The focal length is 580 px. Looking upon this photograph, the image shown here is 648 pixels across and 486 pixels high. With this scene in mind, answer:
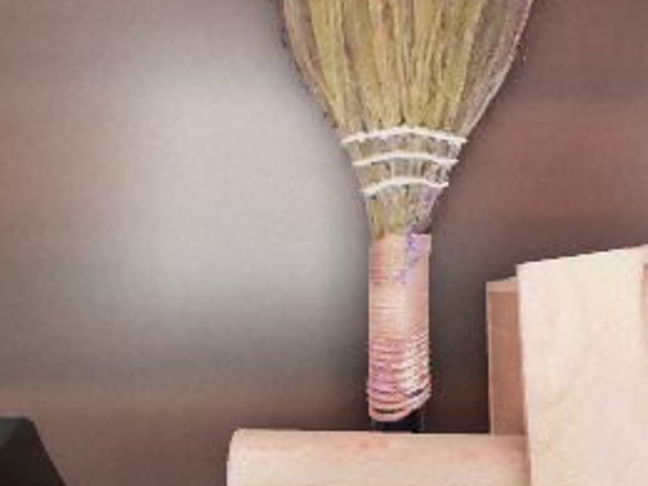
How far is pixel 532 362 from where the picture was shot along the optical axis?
22.4cm

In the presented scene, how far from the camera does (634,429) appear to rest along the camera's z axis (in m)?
0.223

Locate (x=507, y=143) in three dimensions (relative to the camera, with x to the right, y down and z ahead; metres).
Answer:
(0.098, -0.054, 0.291)

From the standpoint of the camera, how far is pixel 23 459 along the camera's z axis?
53mm

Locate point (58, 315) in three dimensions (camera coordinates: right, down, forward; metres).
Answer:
(-0.122, 0.032, 0.287)

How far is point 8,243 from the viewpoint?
28.8 centimetres

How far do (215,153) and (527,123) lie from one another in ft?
0.528

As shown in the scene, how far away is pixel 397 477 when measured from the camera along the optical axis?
22.8cm

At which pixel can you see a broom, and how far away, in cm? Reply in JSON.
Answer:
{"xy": [437, 6], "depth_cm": 26.5}

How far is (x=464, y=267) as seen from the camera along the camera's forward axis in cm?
28.8

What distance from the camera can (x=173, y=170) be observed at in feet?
0.951

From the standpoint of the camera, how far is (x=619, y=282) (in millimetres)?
225
